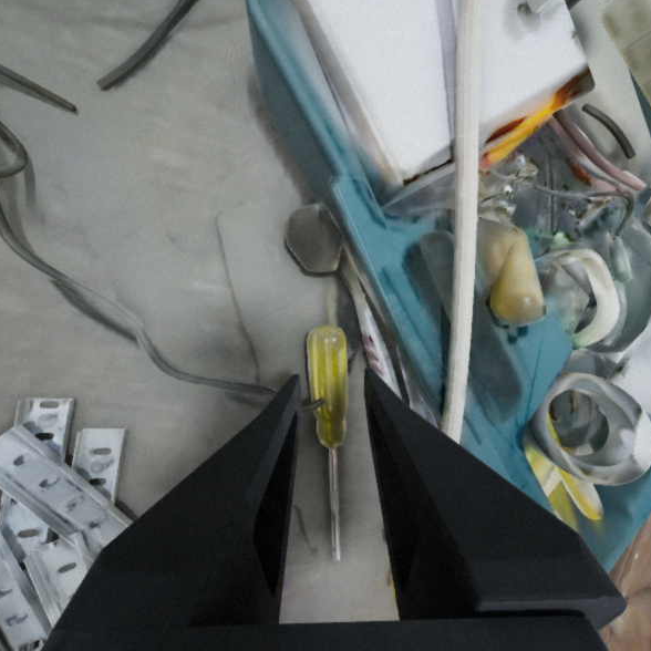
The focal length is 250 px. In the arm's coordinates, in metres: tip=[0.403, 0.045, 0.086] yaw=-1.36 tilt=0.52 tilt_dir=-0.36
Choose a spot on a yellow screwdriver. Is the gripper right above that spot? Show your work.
Yellow screwdriver: pixel (333, 390)
Spot straight below the gripper: (326, 376)
Offset right in the image ≈ 0.004 m
Offset up in the image ≈ -0.007 m
Image right, in the arm's axes = (cos(yaw), sin(yaw)) = (cos(-1.36), sin(-1.36)) = (0.209, -0.978)
Image up, in the arm's axes = (-sin(yaw), cos(yaw)) = (0.978, 0.209)
Move = offset right · image right + offset up · image up = 0.004 · (0.209, -0.978) + (-0.007) · (0.978, 0.209) = (-0.006, -0.005) m
Target = tip + move = (0.403, 0.045) + (-0.006, -0.005) = (0.397, 0.040) m
Length of the move = √((-0.006)² + (-0.005)²) = 0.008 m
Lined up (within 0.02 m)? 0.008 < 0.02, so yes
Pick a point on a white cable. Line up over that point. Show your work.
White cable: pixel (466, 84)
Spot straight below the gripper: (326, 376)
Offset right in the image ≈ 0.043 m
Offset up in the image ≈ 0.113 m
Image right, in the arm's axes = (cos(yaw), sin(yaw)) = (cos(-1.36), sin(-1.36)) = (0.209, -0.978)
Image up, in the arm's axes = (-sin(yaw), cos(yaw)) = (0.978, 0.209)
Move = offset right · image right + offset up · image up = 0.043 · (0.209, -0.978) + 0.113 · (0.978, 0.209) = (0.120, -0.018) m
Target = tip + move = (0.403, 0.045) + (0.120, -0.018) = (0.523, 0.027) m
Length of the move = √(0.120² + (-0.018)²) = 0.121 m
Already lined up (within 0.02 m)? 0.121 ≥ 0.02, so no
